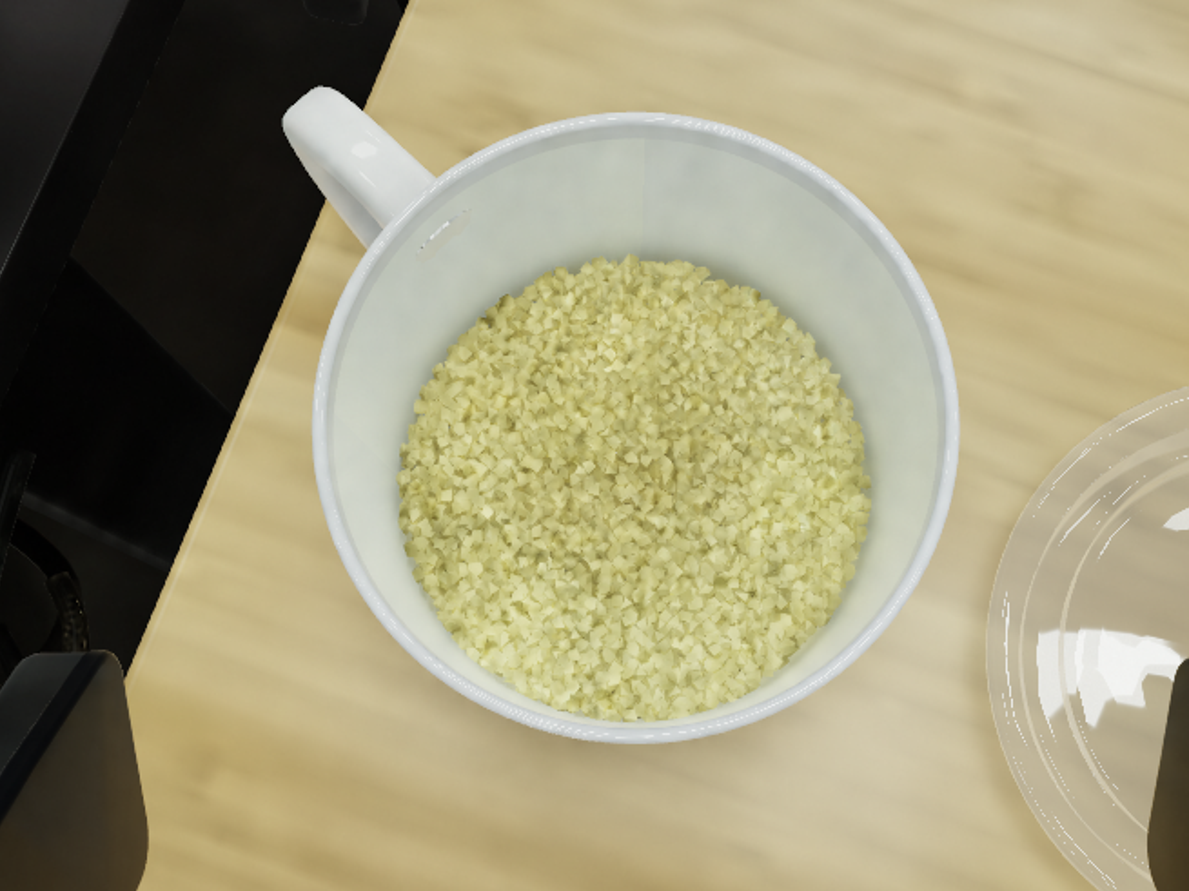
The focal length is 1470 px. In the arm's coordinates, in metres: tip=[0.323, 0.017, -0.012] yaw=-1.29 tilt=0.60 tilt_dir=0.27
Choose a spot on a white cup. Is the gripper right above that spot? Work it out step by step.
White cup: pixel (707, 182)
Spot straight below the gripper: (637, 700)
Error right in the picture ≈ 0.009 m
Error up in the picture ≈ 0.063 m
Picture right, in the arm's axes = (cos(yaw), sin(yaw)) = (cos(-1.29), sin(-1.29)) = (0.277, -0.961)
Picture up, in the arm's axes = (-sin(yaw), cos(yaw)) = (0.961, 0.277)
Move = error right × picture right + error up × picture up = 0.009 × (0.277, -0.961) + 0.063 × (0.961, 0.277) = (0.063, 0.009) m
Target = tip + move = (0.323, 0.017) + (0.063, 0.009) = (0.386, 0.026) m
Length of the move = √(0.063² + 0.009²) = 0.064 m
Lined up (within 0.02 m)? 0.064 ≥ 0.02, so no
